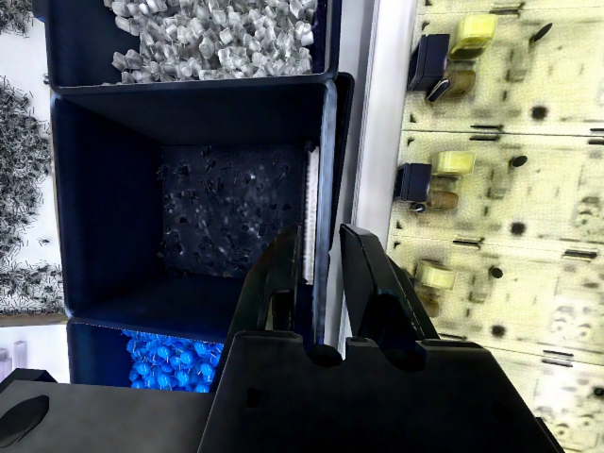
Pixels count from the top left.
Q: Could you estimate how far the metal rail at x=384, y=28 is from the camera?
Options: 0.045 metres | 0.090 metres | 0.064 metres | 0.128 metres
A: 0.128 metres
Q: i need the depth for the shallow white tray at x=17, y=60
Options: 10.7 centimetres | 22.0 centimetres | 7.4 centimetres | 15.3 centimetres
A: 22.0 centimetres
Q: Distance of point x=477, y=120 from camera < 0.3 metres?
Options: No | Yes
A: Yes
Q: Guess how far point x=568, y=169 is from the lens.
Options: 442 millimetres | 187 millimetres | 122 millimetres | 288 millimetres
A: 122 millimetres
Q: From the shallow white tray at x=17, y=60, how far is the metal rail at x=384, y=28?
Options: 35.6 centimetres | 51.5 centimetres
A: 35.6 centimetres
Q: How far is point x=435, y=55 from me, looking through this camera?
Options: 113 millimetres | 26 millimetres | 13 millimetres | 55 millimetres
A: 113 millimetres
